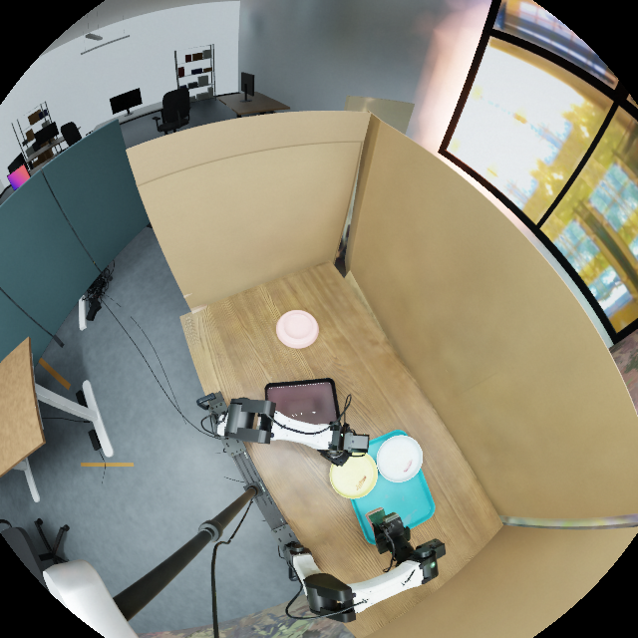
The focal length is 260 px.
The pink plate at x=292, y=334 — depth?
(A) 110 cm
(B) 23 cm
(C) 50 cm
(A) 110 cm

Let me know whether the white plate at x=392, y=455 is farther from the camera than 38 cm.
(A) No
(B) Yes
(B) Yes

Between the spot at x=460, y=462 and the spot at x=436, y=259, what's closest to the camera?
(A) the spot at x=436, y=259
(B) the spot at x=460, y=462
(A) the spot at x=436, y=259

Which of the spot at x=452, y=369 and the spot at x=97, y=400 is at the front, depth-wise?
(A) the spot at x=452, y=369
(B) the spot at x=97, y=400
(A) the spot at x=452, y=369

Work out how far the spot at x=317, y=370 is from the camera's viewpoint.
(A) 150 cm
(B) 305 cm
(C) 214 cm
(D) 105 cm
(D) 105 cm

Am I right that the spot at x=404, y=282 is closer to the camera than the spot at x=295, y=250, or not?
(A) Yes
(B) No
(A) Yes

